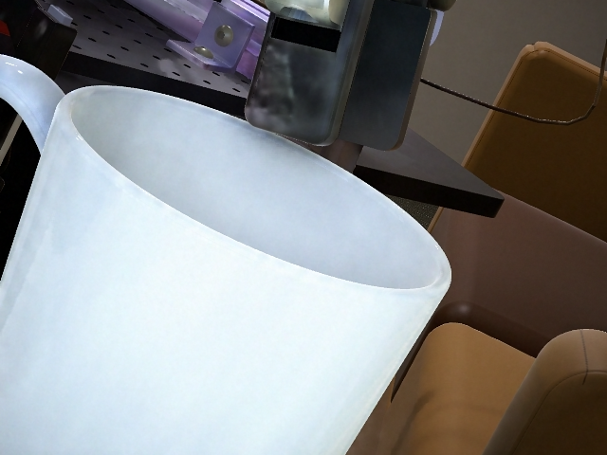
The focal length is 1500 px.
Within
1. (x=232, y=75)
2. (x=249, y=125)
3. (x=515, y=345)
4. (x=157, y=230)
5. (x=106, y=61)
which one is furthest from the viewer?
(x=515, y=345)

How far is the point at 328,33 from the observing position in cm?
34.6

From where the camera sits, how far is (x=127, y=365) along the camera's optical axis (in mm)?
292

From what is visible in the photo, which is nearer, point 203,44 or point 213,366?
point 213,366

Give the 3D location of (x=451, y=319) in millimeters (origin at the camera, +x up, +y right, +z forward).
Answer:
(-113, 182, 1841)

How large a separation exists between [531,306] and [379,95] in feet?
5.158

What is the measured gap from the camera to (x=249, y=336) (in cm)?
28.7

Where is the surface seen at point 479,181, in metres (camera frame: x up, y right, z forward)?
(0.035, 0.132, 1.126)

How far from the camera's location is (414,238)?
34.6 cm

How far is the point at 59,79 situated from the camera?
2.813ft

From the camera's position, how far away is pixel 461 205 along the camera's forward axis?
3.539ft

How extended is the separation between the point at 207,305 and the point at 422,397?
1308mm

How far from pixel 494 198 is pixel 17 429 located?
816 millimetres

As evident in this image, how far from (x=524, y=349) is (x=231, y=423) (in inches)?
61.87

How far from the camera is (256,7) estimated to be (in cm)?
104.0

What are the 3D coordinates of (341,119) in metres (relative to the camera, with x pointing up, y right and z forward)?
(0.025, 0.009, 0.346)

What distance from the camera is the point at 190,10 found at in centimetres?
105.4

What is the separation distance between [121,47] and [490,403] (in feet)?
2.408

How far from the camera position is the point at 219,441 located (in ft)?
0.975

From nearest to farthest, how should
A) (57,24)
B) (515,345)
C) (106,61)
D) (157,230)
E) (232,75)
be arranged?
1. (157,230)
2. (57,24)
3. (106,61)
4. (232,75)
5. (515,345)

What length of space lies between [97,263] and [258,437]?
0.047m

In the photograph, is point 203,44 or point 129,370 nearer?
point 129,370

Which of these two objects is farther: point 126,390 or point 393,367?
point 393,367
